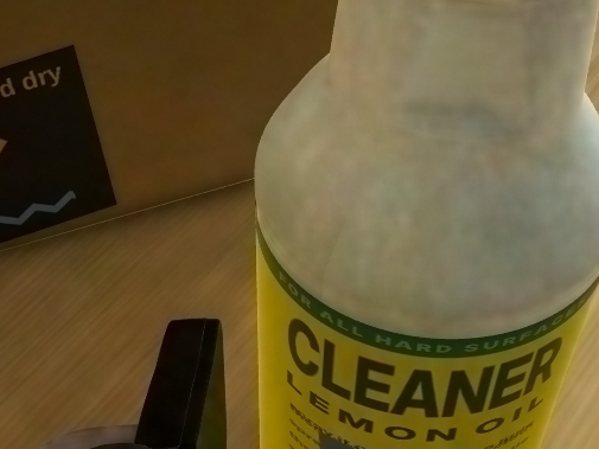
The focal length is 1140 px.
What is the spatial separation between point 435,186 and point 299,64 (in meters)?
0.165

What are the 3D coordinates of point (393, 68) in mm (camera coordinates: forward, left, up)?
(168, -14, 23)

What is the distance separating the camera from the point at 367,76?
173 mm

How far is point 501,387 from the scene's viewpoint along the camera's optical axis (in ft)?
0.669

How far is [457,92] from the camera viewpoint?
0.556 feet

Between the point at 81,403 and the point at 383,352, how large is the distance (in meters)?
0.137

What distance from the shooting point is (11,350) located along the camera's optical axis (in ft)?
1.043

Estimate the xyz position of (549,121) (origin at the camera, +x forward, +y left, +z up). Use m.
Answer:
(0.175, -0.038, 0.016)

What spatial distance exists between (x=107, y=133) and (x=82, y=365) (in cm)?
6.6

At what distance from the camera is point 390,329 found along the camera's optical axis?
19.0 centimetres

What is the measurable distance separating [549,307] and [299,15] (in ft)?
0.516

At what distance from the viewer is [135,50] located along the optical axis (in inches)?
12.18

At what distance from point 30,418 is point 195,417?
0.616 feet

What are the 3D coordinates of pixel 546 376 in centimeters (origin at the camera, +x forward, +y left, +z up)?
(21.2, -4.6, -2.8)

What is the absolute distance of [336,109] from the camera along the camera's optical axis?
18.5cm

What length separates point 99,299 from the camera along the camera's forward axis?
1.086 ft

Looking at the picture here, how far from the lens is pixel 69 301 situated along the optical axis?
1.083 ft
